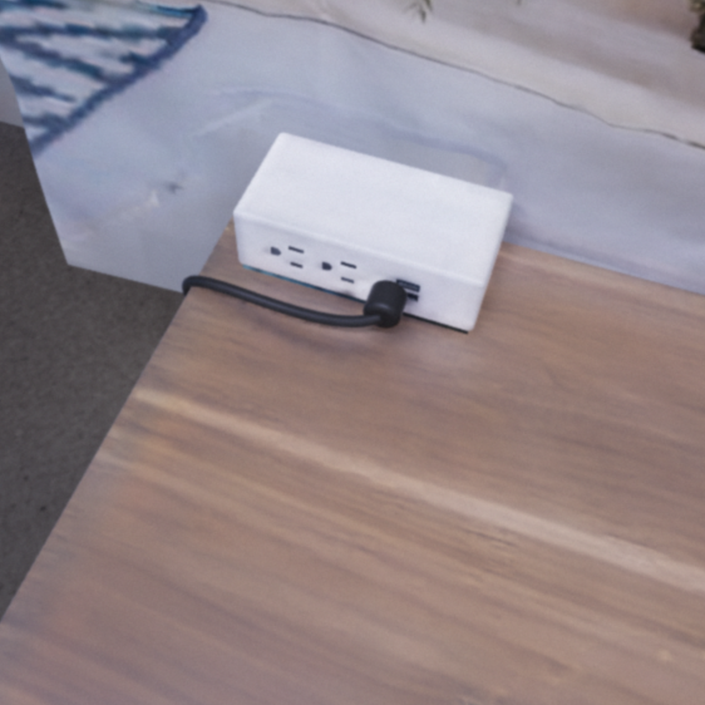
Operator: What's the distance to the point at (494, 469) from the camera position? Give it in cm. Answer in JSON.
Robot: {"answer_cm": 40.7}
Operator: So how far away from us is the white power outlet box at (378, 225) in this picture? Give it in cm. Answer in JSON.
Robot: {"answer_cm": 42.8}
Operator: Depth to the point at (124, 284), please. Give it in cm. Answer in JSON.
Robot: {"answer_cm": 153.6}
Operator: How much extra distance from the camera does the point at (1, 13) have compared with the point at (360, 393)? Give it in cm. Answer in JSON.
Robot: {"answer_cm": 7.4}
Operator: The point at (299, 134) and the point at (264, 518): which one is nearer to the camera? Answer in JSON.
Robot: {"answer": "point at (264, 518)"}
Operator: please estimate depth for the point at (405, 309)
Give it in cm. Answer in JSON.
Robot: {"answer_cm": 44.7}
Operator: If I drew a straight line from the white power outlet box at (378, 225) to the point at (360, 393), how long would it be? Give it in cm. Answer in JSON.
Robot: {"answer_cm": 9.0}
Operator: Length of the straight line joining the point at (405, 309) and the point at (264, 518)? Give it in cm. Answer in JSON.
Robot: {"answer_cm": 13.9}
